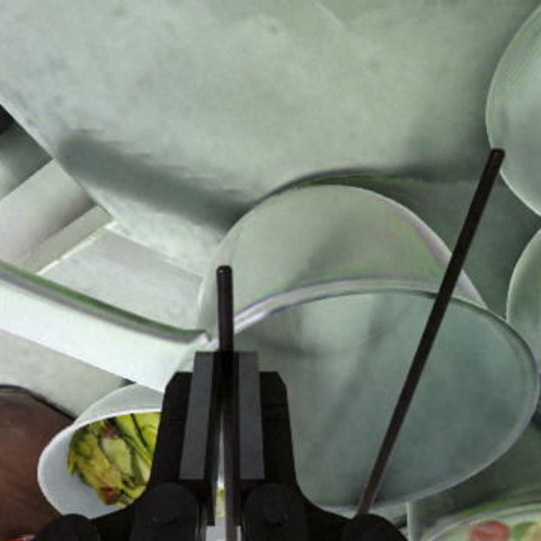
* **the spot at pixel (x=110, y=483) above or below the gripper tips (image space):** below
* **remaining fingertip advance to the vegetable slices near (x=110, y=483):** 7.5 centimetres
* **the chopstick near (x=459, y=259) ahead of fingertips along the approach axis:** 3.6 centimetres
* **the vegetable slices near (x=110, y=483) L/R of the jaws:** left
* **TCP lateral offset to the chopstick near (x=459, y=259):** right 7.1 centimetres
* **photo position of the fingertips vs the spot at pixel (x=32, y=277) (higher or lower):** lower
